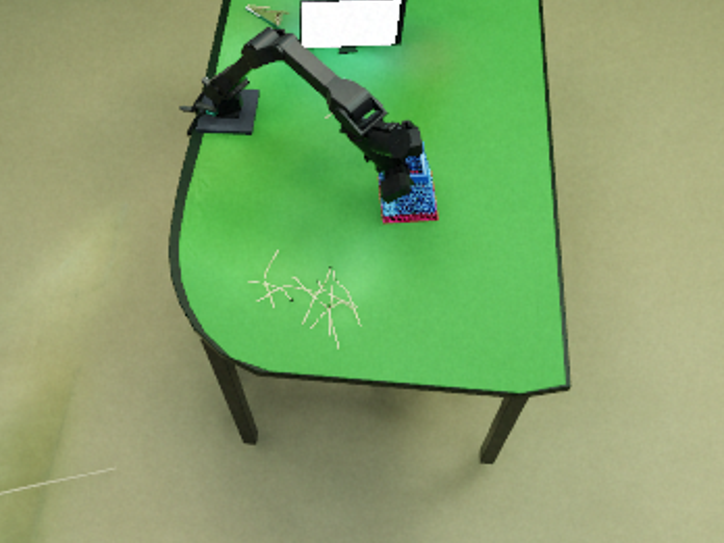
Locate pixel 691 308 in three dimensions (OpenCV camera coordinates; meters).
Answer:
(1.036, 0.116, 2.499)

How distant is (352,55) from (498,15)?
0.42 meters

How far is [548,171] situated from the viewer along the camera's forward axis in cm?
183.2

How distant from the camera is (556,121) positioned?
2883 millimetres

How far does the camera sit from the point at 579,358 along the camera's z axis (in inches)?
94.87

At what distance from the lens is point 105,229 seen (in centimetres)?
263.7

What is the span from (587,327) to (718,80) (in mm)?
1219

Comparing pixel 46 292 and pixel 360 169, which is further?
pixel 46 292

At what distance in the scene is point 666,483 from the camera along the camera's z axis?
222.3 cm

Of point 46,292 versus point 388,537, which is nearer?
point 388,537

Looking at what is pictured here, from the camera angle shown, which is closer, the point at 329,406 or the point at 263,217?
the point at 263,217

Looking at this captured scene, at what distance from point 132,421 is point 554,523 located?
1.25 meters

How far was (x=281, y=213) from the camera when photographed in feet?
5.81

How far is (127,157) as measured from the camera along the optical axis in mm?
2798

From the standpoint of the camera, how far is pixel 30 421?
2289 mm

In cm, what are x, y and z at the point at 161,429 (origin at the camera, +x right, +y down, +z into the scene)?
(-60.6, 47.5, 228.1)

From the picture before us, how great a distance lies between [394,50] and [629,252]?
1.11 m
